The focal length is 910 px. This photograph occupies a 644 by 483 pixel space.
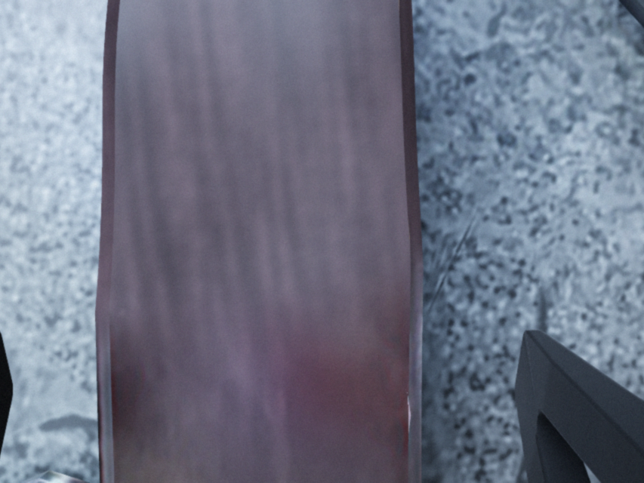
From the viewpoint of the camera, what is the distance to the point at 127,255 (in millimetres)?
181

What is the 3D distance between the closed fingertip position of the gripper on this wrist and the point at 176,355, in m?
0.032

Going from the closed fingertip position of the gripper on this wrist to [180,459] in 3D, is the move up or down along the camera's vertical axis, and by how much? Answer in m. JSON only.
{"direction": "down", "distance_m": 0.024}

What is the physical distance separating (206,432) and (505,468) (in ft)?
0.367

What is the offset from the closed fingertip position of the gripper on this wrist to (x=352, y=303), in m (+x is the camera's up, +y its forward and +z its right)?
(0.008, 0.025, 0.016)

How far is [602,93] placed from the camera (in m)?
0.260

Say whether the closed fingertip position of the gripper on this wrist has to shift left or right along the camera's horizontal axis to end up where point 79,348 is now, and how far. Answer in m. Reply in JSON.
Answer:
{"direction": "left", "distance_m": 0.059}

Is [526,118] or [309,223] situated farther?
[526,118]

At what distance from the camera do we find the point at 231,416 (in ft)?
0.599

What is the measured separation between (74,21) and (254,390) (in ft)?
0.435

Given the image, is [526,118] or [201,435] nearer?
[201,435]

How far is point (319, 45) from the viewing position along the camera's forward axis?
180 millimetres

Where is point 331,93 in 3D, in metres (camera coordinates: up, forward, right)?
(0.029, 0.181, 0.002)

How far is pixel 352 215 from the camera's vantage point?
0.182 meters

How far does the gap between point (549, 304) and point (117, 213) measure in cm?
13.5

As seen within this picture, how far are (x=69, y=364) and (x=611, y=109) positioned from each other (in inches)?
6.75

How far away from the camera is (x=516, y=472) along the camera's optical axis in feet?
0.855

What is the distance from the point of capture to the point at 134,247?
18.1 centimetres

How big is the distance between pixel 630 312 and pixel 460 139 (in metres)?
0.069

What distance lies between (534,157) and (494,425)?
3.05 inches

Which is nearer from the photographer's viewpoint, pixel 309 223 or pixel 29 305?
pixel 309 223

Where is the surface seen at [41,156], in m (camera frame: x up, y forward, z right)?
(0.024, 0.258, -0.080)

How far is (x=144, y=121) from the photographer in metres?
0.179

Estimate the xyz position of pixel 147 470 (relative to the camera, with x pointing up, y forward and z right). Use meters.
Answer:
(-0.046, 0.182, -0.035)

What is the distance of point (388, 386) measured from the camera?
0.181 m
